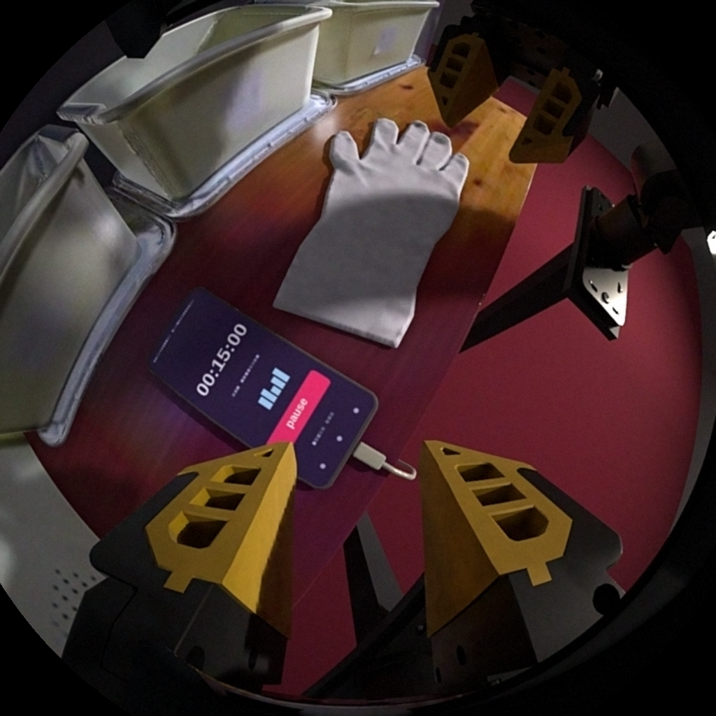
I'd like the distance from the camera to the white container near (267, 59).
14.1 cm.
I'd like the distance from the camera to pixel (142, 182).
18.8 cm.
I'd like the distance from the camera to the white glove near (338, 288).
20.2 cm.
